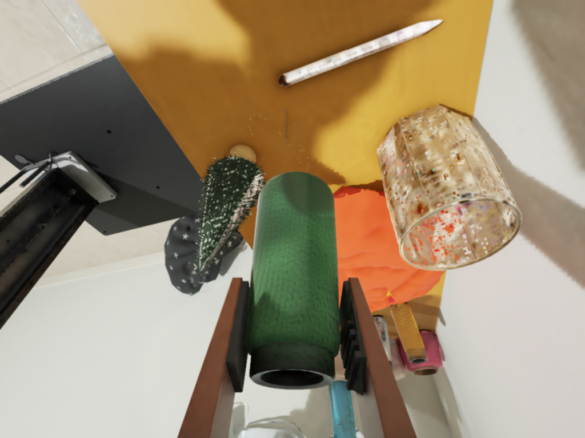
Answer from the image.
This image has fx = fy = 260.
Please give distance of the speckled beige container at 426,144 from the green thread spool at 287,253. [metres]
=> Around 0.17 metres.
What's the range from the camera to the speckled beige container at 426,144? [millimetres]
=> Estimated at 219 millimetres.
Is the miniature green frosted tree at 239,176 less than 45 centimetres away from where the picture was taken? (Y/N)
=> Y
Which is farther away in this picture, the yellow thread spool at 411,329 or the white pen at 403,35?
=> It's the yellow thread spool.
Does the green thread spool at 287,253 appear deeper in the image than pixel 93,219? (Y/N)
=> N
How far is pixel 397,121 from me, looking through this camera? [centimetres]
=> That's 26 centimetres.
